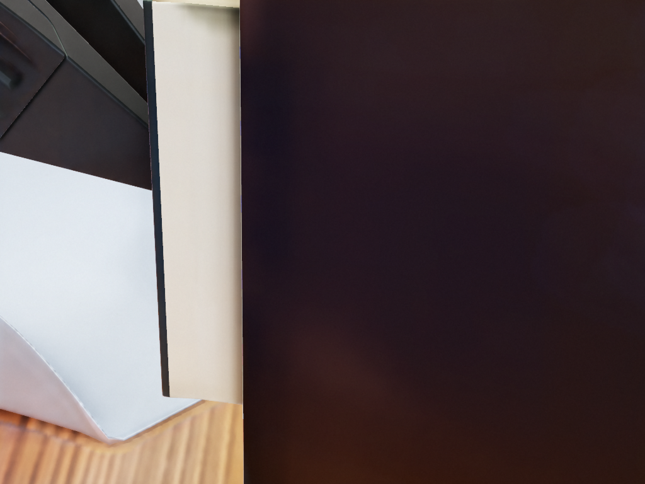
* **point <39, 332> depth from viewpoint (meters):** 0.471
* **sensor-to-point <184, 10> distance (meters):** 0.231
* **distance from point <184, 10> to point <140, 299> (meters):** 0.268
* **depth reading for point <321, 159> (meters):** 0.231
